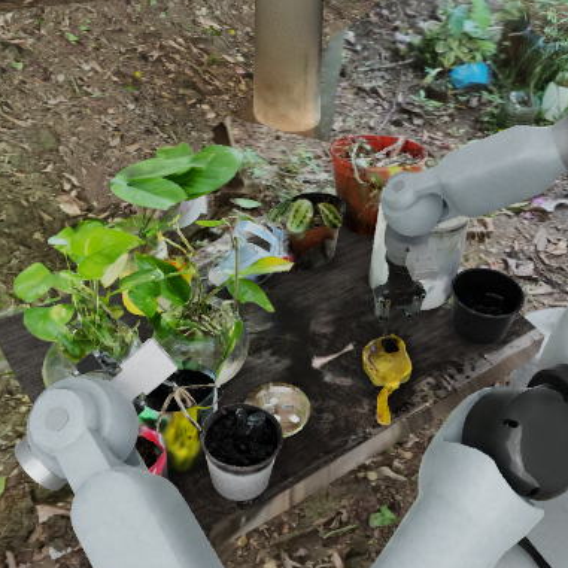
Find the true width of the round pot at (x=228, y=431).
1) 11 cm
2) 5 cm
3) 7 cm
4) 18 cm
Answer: 1
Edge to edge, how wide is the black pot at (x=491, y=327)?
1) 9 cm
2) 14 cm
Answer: 2
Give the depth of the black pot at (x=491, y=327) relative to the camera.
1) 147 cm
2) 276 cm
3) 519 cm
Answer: 1
